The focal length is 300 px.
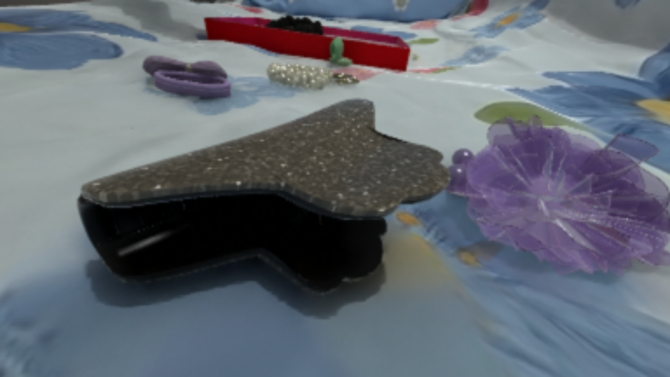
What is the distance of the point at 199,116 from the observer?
0.624 ft

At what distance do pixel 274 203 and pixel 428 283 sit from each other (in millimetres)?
52

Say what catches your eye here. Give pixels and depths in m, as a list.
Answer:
- purple hair accessory (171, 75): 0.217 m
- white pearl hair tie (307, 75): 0.260 m
- purple hair tie (552, 185): 0.109 m

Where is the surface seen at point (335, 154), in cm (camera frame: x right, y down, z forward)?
(0.1, -0.8, 7.4)

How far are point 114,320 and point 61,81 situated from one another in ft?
0.67

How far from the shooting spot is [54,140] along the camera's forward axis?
0.14 meters

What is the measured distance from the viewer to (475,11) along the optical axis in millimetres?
769

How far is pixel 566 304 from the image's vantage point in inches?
3.04

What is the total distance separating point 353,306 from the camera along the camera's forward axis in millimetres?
72

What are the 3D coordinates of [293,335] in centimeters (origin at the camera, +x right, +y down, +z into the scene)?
(-0.9, 3.2, 6.4)

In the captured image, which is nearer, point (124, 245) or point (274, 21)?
point (124, 245)

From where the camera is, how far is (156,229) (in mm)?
75

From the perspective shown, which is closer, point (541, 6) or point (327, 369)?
point (327, 369)

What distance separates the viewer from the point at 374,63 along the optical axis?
1.406 ft

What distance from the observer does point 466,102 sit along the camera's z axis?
0.24m

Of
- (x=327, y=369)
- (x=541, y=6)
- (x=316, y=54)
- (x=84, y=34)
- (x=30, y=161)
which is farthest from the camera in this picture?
(x=541, y=6)

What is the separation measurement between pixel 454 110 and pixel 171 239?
8.59 inches

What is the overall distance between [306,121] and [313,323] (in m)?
0.05
